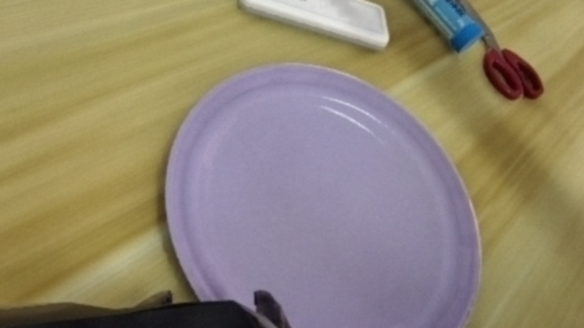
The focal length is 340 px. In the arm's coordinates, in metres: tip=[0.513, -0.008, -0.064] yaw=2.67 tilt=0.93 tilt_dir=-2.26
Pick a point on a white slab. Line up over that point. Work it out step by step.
White slab: at (307, 14)
Going straight down, the gripper lands at: (209, 301)
Gap right in the image ≈ 0.067 m
Gap up in the image ≈ 0.224 m
Image right, in the arm's axes = (cos(yaw), sin(yaw)) = (cos(2.67), sin(2.67)) = (-0.891, 0.454)
Image up, in the arm's axes = (-sin(yaw), cos(yaw)) = (-0.454, -0.891)
Move = gap right · image right + gap up · image up = 0.067 · (-0.891, 0.454) + 0.224 · (-0.454, -0.891) = (-0.161, -0.169) m
New position = tip + move = (0.513, -0.008) + (-0.161, -0.169) = (0.352, -0.177) m
Distance to move = √((-0.161)² + (-0.169)²) = 0.233 m
Already lined up (within 0.02 m)? 0.233 ≥ 0.02, so no
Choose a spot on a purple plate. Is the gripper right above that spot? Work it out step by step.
Purple plate: at (404, 243)
Going straight down, the gripper lands at: (209, 301)
Gap right in the image ≈ 0.127 m
Gap up in the image ≈ 0.042 m
Image right, in the arm's axes = (cos(yaw), sin(yaw)) = (cos(2.67), sin(2.67)) = (-0.891, 0.454)
Image up, in the arm's axes = (-sin(yaw), cos(yaw)) = (-0.454, -0.891)
Move = gap right · image right + gap up · image up = 0.127 · (-0.891, 0.454) + 0.042 · (-0.454, -0.891) = (-0.132, 0.020) m
New position = tip + move = (0.513, -0.008) + (-0.132, 0.020) = (0.381, 0.012) m
Distance to move = √((-0.132)² + 0.020²) = 0.134 m
Lined up (within 0.02 m)? 0.134 ≥ 0.02, so no
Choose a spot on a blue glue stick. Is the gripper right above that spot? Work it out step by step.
Blue glue stick: at (442, 18)
Going straight down, the gripper lands at: (209, 301)
Gap right in the image ≈ 0.208 m
Gap up in the image ≈ 0.270 m
Image right, in the arm's axes = (cos(yaw), sin(yaw)) = (cos(2.67), sin(2.67)) = (-0.891, 0.454)
Image up, in the arm's axes = (-sin(yaw), cos(yaw)) = (-0.454, -0.891)
Move = gap right · image right + gap up · image up = 0.208 · (-0.891, 0.454) + 0.270 · (-0.454, -0.891) = (-0.308, -0.146) m
New position = tip + move = (0.513, -0.008) + (-0.308, -0.146) = (0.205, -0.154) m
Distance to move = √((-0.308)² + (-0.146)²) = 0.341 m
Lined up (within 0.02 m)? 0.341 ≥ 0.02, so no
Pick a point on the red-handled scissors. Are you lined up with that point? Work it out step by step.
Red-handled scissors: at (512, 73)
Going straight down, the gripper lands at: (209, 301)
Gap right in the image ≈ 0.287 m
Gap up in the image ≈ 0.228 m
Image right, in the arm's axes = (cos(yaw), sin(yaw)) = (cos(2.67), sin(2.67)) = (-0.891, 0.454)
Image up, in the arm's axes = (-sin(yaw), cos(yaw)) = (-0.454, -0.891)
Move = gap right · image right + gap up · image up = 0.287 · (-0.891, 0.454) + 0.228 · (-0.454, -0.891) = (-0.359, -0.073) m
New position = tip + move = (0.513, -0.008) + (-0.359, -0.073) = (0.154, -0.081) m
Distance to move = √((-0.359)² + (-0.073)²) = 0.366 m
Lined up (within 0.02 m)? 0.366 ≥ 0.02, so no
